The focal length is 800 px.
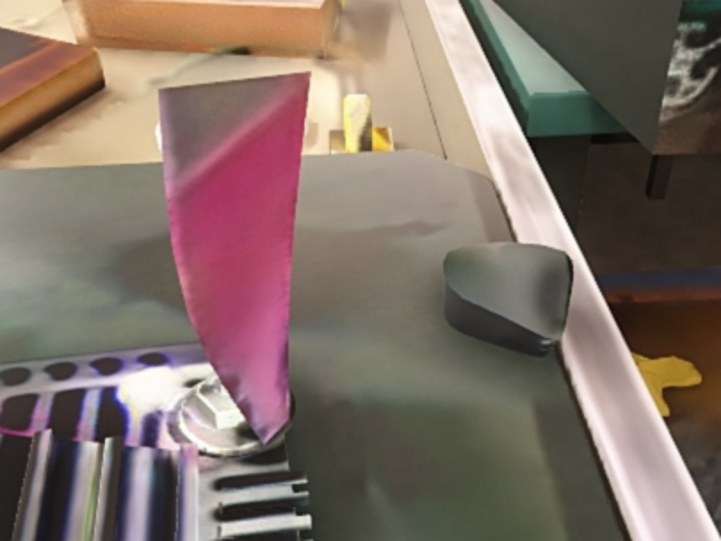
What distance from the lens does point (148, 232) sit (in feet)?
1.064

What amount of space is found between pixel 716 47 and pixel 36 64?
453 millimetres

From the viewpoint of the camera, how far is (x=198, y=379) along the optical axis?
0.229 m

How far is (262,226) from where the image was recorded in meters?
0.153

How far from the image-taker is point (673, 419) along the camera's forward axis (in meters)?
0.844

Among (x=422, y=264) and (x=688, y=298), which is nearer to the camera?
(x=422, y=264)

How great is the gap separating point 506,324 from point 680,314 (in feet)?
2.656

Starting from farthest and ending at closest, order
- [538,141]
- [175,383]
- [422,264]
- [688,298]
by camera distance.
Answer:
[688,298]
[538,141]
[422,264]
[175,383]

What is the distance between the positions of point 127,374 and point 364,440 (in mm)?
71

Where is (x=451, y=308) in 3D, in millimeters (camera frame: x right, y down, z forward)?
(30, 13, 263)

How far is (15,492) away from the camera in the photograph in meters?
0.192

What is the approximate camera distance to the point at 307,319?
275 mm

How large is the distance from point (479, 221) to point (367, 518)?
0.151 metres

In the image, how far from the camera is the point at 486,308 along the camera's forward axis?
24.8cm

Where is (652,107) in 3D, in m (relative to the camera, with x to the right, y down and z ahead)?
(0.131, -0.073, 0.361)

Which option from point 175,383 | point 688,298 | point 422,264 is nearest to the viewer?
point 175,383

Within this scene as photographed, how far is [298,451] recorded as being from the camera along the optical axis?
0.742ft

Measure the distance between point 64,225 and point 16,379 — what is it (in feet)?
0.376

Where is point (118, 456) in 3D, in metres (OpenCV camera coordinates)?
(-0.060, 0.046, 0.197)

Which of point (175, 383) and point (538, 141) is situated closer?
point (175, 383)

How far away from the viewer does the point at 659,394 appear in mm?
851

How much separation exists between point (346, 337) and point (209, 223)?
0.413 ft
